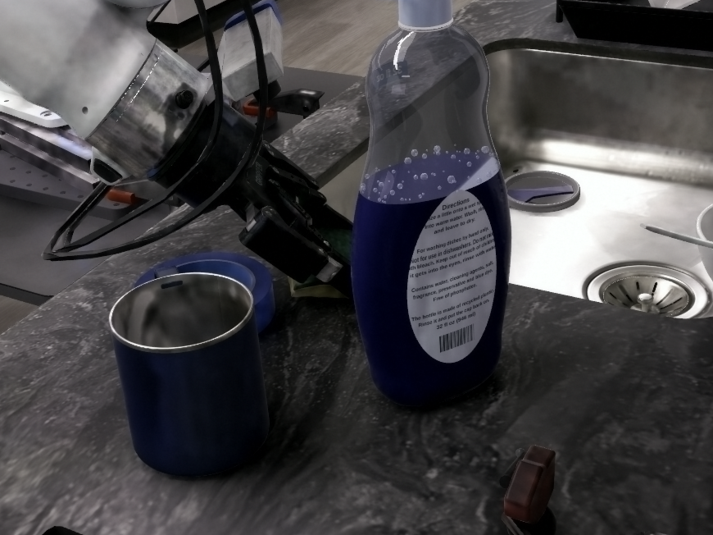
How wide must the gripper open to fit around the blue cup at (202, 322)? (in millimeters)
85
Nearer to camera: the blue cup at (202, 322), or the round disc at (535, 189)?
blue cup
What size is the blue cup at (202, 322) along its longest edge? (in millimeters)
137
